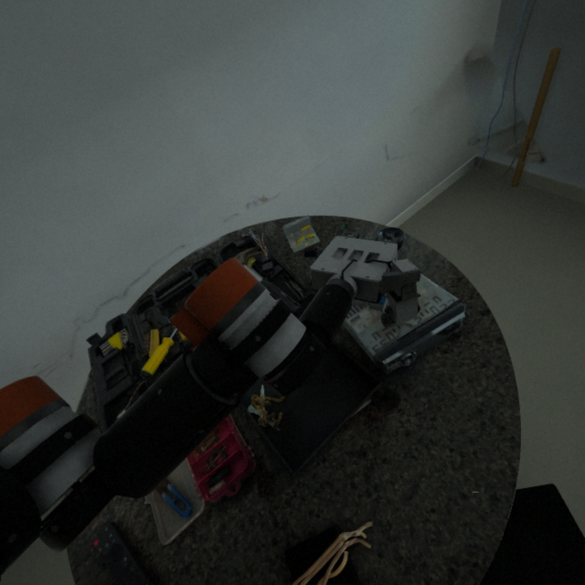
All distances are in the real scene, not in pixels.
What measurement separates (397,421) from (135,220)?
91.4cm

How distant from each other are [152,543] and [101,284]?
0.769m

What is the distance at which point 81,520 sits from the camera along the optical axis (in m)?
0.282

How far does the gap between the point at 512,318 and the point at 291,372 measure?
1382 millimetres

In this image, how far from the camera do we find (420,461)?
505 millimetres

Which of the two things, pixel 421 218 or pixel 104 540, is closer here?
pixel 104 540

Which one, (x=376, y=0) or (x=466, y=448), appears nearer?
(x=466, y=448)

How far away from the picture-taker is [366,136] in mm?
1311

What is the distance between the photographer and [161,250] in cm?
108.2

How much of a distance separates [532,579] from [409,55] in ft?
5.233

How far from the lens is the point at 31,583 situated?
1274 millimetres

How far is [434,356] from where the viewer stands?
59.2cm

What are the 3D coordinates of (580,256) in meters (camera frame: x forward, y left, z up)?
(1.384, -1.269, 0.159)

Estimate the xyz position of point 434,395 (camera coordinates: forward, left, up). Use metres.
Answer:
(0.554, -0.250, -0.181)

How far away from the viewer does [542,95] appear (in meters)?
1.348

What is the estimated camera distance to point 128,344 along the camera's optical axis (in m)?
0.829

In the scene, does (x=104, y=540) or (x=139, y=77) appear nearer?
(x=104, y=540)
